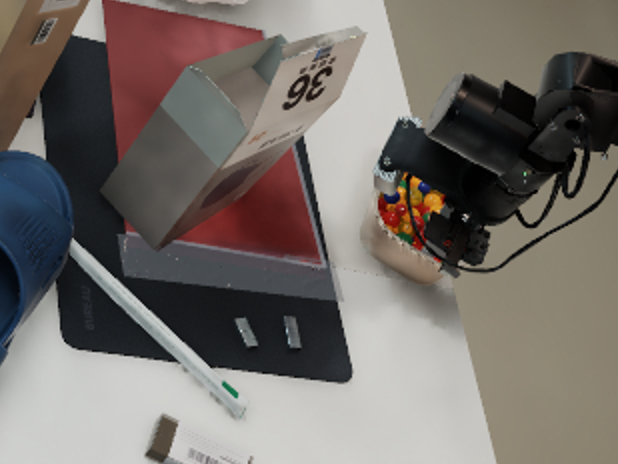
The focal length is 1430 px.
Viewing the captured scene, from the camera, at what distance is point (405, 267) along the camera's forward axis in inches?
56.78

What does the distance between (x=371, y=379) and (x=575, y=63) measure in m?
0.37

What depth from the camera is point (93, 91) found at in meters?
1.39

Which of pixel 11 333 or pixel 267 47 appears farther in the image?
pixel 267 47

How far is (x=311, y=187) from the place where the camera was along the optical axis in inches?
57.51

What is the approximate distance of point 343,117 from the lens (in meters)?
1.56

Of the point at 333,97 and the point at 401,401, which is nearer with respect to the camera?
the point at 333,97

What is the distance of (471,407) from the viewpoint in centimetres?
139.7

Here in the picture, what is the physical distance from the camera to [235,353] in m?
1.28

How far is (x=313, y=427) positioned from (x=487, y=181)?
270mm

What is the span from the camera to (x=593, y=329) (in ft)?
9.10

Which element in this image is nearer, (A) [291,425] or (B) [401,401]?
(A) [291,425]

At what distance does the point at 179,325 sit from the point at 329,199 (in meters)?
0.27

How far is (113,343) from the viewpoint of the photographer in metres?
1.22

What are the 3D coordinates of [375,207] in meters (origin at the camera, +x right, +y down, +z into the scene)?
(0.066, -0.025, 1.421)

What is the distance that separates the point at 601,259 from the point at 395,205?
5.050 feet

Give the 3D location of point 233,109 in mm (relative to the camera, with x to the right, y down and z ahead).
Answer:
(-63, -101, 1180)
